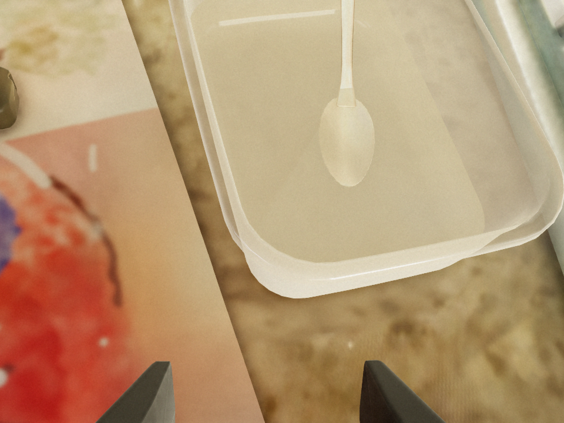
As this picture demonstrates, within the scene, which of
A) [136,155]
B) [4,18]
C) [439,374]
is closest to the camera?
[439,374]

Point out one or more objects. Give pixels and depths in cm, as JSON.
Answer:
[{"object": "metal spoon", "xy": [349, 21], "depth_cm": 22.9}]

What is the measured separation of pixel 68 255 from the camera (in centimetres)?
20.1

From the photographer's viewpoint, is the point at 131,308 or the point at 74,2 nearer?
the point at 131,308

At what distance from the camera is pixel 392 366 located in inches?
7.92

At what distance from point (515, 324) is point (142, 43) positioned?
18.9cm

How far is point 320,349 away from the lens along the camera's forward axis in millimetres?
200

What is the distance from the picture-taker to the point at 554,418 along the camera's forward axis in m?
0.200

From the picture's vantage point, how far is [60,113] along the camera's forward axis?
227 millimetres

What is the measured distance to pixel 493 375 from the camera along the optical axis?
20.5 cm

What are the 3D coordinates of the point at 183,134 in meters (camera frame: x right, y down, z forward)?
(-0.039, -0.031, 0.234)

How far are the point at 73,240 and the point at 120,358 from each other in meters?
0.045

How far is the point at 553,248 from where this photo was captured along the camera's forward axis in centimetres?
23.3

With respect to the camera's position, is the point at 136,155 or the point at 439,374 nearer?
the point at 439,374

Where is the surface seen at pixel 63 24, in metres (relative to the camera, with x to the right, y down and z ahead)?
(-0.093, -0.079, 0.249)

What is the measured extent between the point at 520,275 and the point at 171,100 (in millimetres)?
154

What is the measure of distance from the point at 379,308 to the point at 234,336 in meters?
0.053

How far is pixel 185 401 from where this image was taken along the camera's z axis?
0.184 meters
